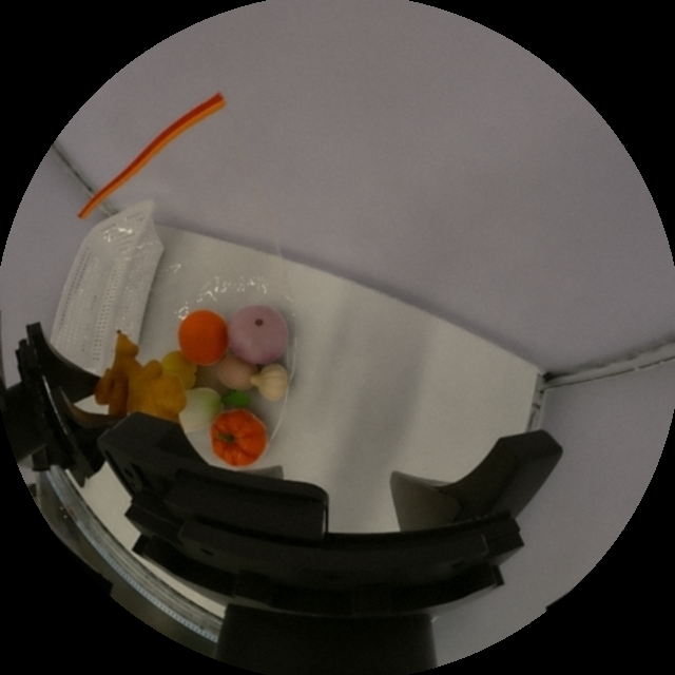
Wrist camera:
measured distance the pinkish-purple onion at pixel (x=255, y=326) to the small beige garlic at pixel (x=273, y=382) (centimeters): 7.0
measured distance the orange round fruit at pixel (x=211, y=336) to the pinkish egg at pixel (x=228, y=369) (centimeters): 4.6
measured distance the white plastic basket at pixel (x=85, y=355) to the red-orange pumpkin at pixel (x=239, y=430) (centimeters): 45.7
